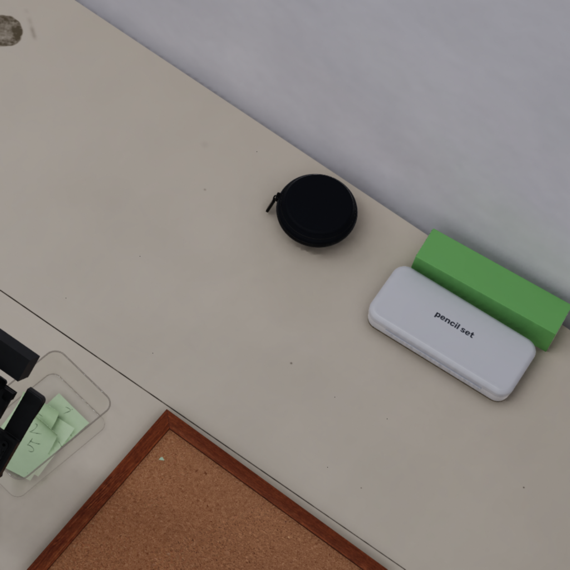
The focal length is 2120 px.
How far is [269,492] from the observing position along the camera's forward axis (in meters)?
2.463

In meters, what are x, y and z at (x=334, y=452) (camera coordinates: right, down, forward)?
(0.059, 0.199, 2.519)

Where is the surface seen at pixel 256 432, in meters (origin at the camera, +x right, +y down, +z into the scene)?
(-0.033, 0.176, 2.516)

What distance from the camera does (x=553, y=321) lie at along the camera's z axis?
102.23 inches

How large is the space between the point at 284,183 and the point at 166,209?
6.26 inches

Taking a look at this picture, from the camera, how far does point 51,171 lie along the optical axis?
2652 mm

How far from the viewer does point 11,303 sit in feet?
8.375

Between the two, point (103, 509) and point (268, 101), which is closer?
point (103, 509)

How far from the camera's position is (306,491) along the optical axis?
8.164 ft

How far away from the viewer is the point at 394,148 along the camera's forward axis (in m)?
2.615

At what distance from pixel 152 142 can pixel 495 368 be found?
52.6 centimetres

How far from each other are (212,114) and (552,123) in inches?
20.30

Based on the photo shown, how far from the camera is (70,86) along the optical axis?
8.919ft

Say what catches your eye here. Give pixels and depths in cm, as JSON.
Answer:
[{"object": "white case", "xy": [398, 318], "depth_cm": 258.6}, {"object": "black round zip case", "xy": [302, 211], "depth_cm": 261.3}]

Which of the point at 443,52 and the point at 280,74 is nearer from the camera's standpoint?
the point at 443,52

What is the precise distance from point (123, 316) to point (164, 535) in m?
0.294

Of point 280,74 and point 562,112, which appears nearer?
point 562,112

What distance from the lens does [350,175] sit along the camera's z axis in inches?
106.77
